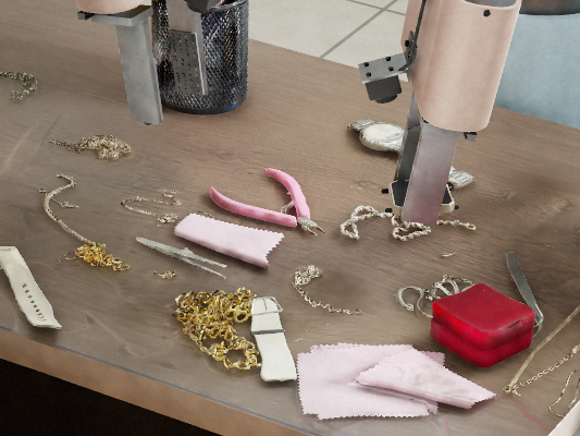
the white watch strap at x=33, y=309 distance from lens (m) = 1.8
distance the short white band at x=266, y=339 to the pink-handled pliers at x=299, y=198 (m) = 0.2
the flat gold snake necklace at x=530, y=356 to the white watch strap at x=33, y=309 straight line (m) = 0.4
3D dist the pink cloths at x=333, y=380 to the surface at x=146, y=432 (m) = 0.2
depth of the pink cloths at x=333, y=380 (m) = 1.7
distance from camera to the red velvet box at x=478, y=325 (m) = 1.8
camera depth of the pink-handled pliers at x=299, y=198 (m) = 1.9
